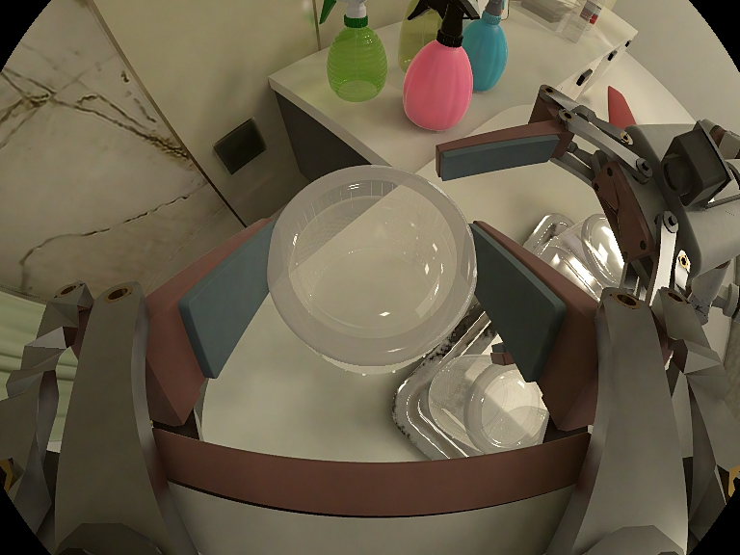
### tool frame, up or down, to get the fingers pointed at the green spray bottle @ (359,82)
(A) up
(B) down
A

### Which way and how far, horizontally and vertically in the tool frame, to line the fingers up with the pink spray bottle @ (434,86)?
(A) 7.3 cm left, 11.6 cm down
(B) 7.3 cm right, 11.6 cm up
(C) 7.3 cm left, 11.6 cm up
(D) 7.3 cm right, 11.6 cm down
B

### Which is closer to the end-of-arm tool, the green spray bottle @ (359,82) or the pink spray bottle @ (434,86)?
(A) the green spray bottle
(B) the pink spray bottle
B

